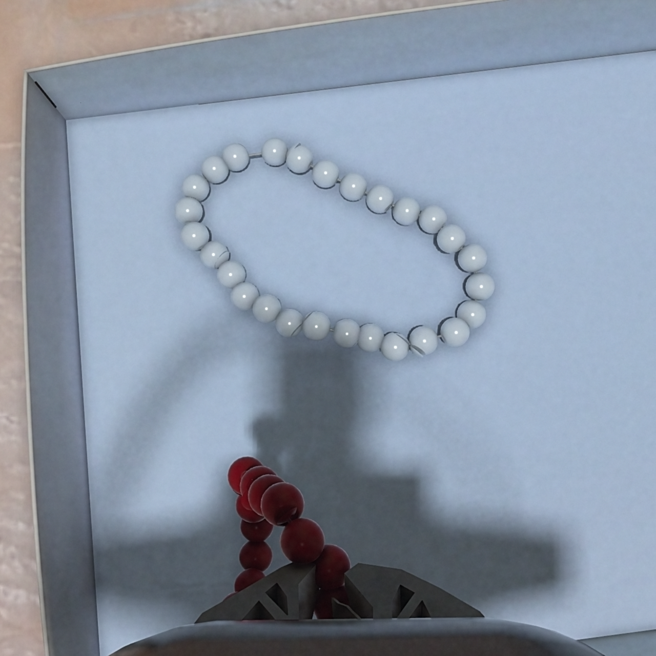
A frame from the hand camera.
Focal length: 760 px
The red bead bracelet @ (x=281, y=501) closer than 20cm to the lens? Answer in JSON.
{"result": true}
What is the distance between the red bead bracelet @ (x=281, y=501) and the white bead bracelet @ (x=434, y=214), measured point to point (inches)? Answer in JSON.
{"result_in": 5.3}
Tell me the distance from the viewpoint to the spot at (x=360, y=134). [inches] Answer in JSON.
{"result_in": 11.2}
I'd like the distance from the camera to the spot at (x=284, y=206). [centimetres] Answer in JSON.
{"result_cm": 28.0}
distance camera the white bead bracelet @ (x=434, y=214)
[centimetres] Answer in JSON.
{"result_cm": 26.7}
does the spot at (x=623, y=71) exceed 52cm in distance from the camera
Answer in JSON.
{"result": false}
